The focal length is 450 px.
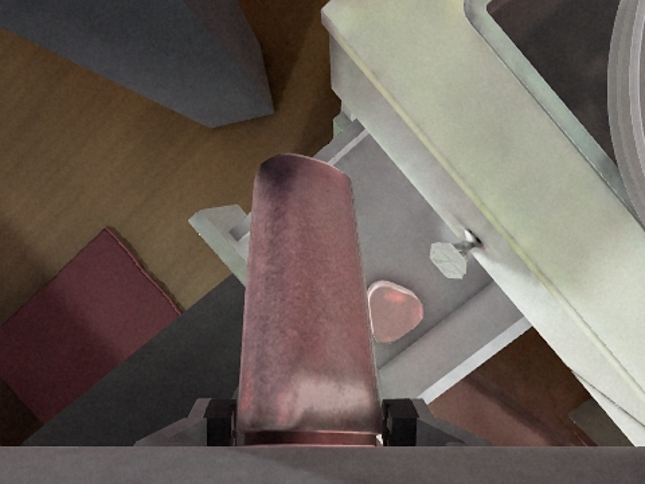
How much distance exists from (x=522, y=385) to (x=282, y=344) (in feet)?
3.24

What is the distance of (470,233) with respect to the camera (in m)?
0.28

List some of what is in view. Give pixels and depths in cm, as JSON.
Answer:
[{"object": "pink container", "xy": [327, 351], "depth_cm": 15.6}]

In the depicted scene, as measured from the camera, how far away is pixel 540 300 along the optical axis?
253mm

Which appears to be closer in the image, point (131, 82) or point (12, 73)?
point (131, 82)

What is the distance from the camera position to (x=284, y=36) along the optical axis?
91.4 centimetres

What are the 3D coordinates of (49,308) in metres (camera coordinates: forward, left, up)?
(0.981, 0.622, -0.151)

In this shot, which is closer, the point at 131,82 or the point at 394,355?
the point at 394,355

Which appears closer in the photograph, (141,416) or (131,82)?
(141,416)

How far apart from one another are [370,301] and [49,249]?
0.86m

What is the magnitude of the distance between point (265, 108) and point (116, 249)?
452 mm

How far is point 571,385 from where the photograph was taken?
38.76 inches

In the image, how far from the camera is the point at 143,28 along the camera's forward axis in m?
0.40

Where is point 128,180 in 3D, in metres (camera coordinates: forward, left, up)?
(0.959, 0.427, 0.135)

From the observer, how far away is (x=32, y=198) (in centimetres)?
97.0

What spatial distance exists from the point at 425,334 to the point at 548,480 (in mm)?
384

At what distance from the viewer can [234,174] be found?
0.95 m

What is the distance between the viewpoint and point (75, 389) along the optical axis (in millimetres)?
1003
